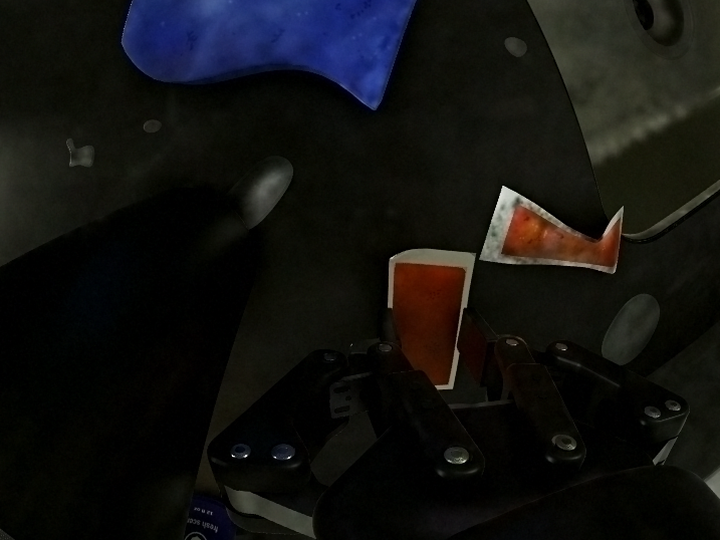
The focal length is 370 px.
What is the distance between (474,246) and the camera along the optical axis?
17.1cm

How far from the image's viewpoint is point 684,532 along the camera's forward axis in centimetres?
2.3

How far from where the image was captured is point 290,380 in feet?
0.334

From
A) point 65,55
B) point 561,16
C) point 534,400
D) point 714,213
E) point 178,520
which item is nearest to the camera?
point 178,520

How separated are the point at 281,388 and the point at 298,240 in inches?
3.29

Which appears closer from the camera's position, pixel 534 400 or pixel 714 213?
pixel 534 400

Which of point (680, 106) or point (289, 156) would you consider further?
point (680, 106)

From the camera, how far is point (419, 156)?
152 mm

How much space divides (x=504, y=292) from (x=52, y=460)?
0.191 m

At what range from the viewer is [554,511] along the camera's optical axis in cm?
3.3

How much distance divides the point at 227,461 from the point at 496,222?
147mm

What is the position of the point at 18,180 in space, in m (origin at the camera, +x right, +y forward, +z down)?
(-0.197, 0.143, -0.051)

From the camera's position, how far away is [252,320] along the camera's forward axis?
0.603 feet

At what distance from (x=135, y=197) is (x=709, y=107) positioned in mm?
512

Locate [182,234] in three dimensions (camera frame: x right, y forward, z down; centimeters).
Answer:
(-5.7, 10.8, -1.1)

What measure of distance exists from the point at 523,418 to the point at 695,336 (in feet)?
0.875

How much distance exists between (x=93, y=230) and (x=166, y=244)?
0.022 metres

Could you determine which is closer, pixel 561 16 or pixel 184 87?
pixel 184 87

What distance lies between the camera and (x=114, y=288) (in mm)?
69

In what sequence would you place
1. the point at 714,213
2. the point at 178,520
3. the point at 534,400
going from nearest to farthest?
the point at 178,520 < the point at 534,400 < the point at 714,213

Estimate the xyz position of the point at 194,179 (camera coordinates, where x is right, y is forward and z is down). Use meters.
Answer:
(-0.075, 0.152, -0.041)

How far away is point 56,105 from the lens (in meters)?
0.130

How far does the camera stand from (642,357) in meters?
0.212
